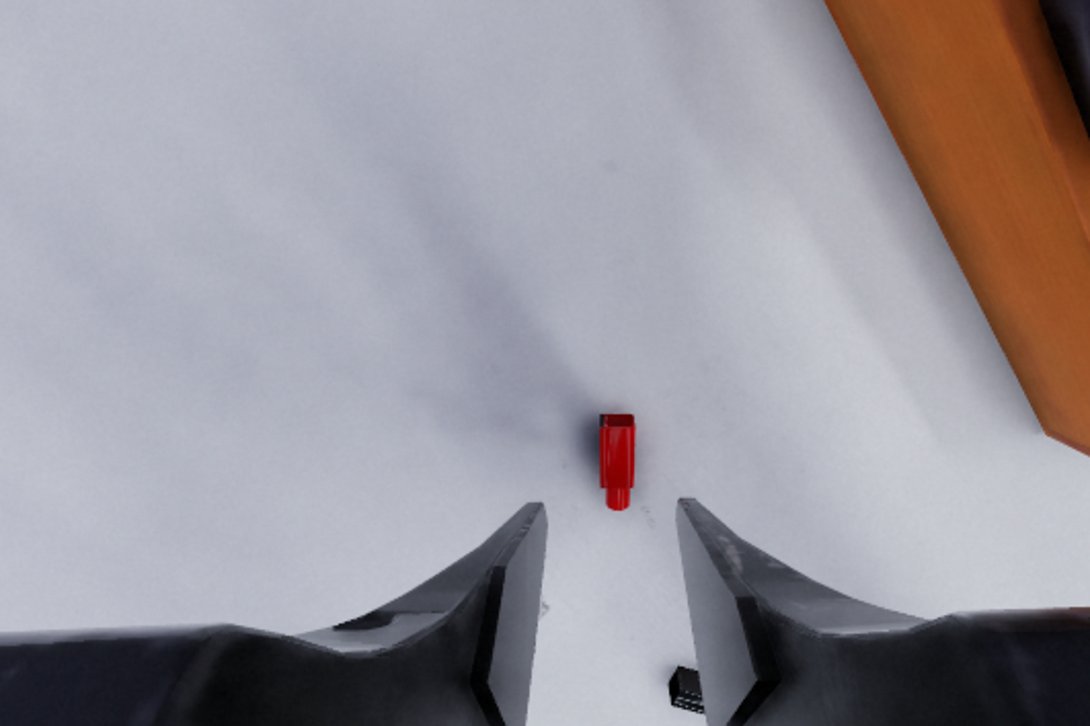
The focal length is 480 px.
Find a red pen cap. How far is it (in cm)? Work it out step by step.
Pixel: (618, 437)
Endpoints: (617, 414), (617, 510)
Size in the image = 510 - 414 = 96 px
Physical size ≈ 3.5 cm
Depth = focal length * physical size / size in the image = 480 * 3.5 / 96 = 17.5 cm
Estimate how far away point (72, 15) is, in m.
0.123
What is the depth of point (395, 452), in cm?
17.4
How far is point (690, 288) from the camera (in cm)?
15.4
